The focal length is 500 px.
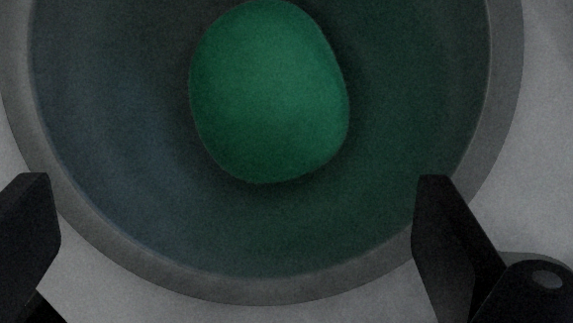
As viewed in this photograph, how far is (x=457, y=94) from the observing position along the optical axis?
0.18 m

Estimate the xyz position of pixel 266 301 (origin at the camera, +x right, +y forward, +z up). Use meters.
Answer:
(-0.007, 0.180, -0.050)

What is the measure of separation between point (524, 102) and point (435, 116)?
0.101ft

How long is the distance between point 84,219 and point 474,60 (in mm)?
141

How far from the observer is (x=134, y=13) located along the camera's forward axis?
19.3cm

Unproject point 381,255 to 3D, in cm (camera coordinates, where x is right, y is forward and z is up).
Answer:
(3.3, 17.6, -3.2)

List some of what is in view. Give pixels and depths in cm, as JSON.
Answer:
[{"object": "green toy", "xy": [260, 74], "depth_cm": 16.0}]

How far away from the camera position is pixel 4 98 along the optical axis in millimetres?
158

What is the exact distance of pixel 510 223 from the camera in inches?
7.00

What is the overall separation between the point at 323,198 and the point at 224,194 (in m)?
0.04

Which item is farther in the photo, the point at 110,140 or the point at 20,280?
the point at 110,140

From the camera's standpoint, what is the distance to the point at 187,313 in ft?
0.60

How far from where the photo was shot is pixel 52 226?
0.391ft

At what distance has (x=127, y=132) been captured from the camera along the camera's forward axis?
0.648 feet

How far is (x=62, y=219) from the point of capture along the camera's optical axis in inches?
6.81

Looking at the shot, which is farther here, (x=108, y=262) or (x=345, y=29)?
(x=345, y=29)

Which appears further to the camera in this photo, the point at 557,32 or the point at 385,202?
the point at 385,202

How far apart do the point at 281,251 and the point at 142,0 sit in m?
0.11
